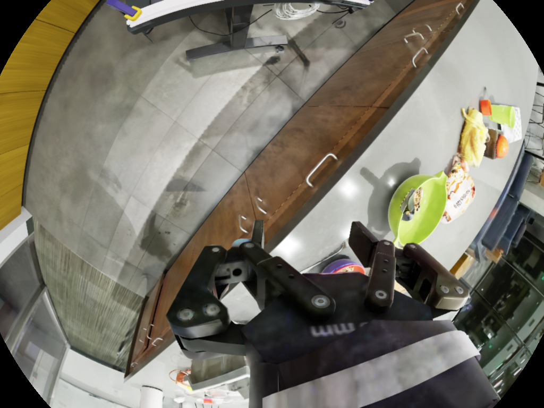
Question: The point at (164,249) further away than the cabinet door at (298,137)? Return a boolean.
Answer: true

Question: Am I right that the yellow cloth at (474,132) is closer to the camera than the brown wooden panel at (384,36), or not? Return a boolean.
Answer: true

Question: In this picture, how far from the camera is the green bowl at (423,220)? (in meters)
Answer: Maybe 0.48 meters.

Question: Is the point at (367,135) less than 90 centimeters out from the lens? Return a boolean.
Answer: true

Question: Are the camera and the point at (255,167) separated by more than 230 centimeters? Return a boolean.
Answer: false

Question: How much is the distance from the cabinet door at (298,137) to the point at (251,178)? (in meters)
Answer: Best guess: 0.31 meters.

